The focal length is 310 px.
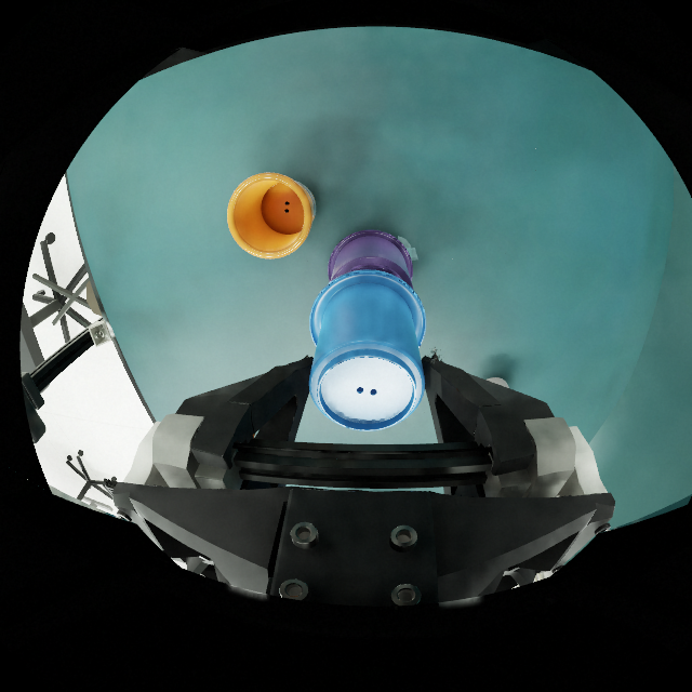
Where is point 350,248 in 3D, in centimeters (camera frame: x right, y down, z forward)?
(0.4, -7.6, 23.5)

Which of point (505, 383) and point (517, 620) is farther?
point (505, 383)

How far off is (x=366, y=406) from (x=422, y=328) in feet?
0.25

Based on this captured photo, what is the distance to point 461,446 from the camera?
0.09 meters

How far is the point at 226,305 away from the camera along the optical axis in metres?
0.30

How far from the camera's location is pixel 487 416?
8.3 cm

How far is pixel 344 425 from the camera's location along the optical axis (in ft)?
0.49

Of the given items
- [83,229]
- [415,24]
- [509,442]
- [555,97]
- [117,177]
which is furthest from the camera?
[83,229]

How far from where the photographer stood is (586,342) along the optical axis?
0.29 meters

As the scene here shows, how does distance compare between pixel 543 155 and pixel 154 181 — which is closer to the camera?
pixel 543 155

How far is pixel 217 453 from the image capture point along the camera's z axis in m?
0.08

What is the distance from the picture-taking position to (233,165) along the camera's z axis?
22.8 centimetres

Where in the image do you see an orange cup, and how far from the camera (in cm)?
(256, 202), 22.8 cm

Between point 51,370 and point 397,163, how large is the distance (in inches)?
16.50

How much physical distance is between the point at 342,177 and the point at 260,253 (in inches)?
3.80

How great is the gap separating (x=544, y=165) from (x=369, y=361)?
0.24 metres

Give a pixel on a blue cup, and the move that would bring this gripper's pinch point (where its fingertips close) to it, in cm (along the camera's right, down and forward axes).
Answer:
(368, 361), offset (-0.2, -0.2, -2.9)

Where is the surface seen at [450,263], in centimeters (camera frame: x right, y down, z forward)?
(9.3, -7.4, 26.3)

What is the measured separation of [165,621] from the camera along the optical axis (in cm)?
2.0
